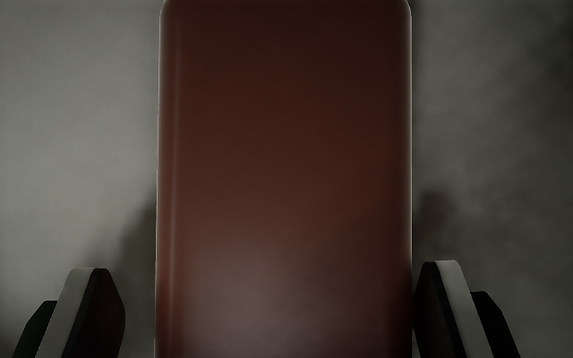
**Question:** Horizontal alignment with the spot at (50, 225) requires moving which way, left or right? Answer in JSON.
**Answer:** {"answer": "left"}

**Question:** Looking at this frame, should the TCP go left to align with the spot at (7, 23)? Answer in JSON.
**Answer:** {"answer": true}

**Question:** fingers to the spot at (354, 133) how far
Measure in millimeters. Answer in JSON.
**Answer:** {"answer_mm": 37}

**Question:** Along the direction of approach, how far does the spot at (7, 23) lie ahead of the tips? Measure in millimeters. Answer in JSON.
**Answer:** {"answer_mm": 58}

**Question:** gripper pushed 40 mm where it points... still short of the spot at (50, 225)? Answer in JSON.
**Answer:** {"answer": false}

